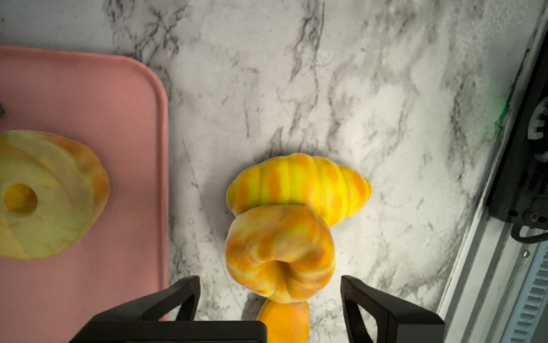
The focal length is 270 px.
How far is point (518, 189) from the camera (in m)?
0.262
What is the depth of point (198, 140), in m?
0.237
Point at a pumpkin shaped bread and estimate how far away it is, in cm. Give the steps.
Location: (298, 256)
Edge pixels: (224, 254), (335, 254)
Apparent span = 335 − 224 = 111 px
Physical span ≈ 8.3 cm
Depth = focal length × physical span / apparent span = 270 × 8.3 / 111 = 20.2 cm
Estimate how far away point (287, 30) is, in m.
0.228
